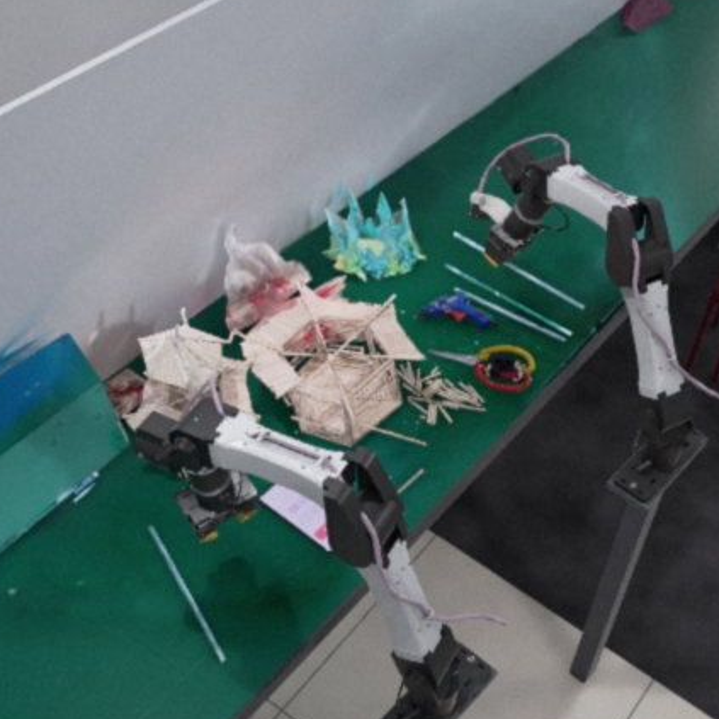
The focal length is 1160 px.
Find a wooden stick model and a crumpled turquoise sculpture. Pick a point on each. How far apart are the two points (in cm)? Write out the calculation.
Wooden stick model: pixel (337, 429), depth ≈ 204.5 cm
Crumpled turquoise sculpture: pixel (383, 233), depth ≈ 232.3 cm
Difference across the image ≈ 38.4 cm
Depth difference = 232.3 − 204.5 = 27.8 cm
Total distance = √(difference across the image² + depth difference²) = √(38.4² + 27.8²) = 47.4 cm
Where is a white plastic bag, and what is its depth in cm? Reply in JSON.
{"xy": [250, 291], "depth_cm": 219.1}
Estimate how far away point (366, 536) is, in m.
1.421
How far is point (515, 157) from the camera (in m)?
2.074
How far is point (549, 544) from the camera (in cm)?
280.6
